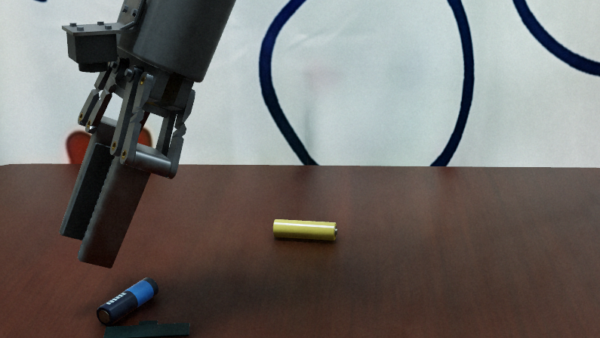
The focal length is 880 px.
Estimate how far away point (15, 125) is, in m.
0.870
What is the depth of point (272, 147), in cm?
85.4
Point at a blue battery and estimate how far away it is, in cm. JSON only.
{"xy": [111, 310], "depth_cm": 56.2}
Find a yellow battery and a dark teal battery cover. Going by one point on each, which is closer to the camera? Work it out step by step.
Yellow battery: at (318, 228), depth ≈ 68.2 cm
Dark teal battery cover: at (149, 330), depth ≈ 55.7 cm
Compare the depths: 55.7 < 68.2
Closer: dark teal battery cover
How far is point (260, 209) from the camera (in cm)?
75.1
